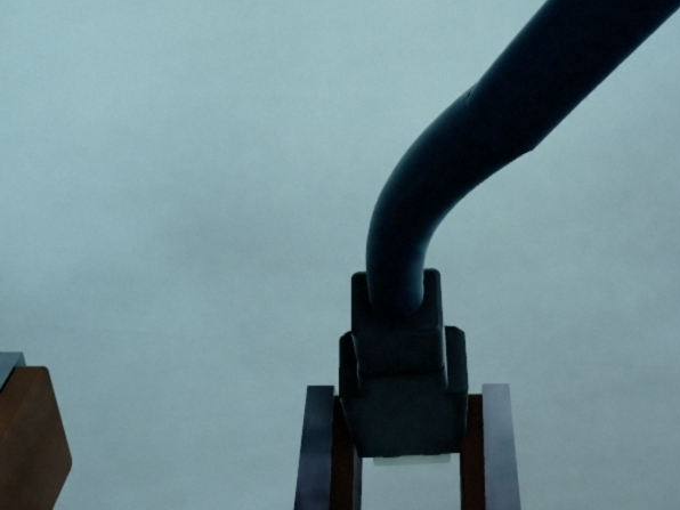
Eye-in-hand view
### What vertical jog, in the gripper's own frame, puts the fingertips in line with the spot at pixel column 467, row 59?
0.9 inches down

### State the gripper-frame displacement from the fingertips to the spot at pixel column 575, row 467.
2.4 inches right / 8.3 inches down / 7.7 inches forward

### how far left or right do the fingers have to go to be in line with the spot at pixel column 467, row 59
0.5 inches right

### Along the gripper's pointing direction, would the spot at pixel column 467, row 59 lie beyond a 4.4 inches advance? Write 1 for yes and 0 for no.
1

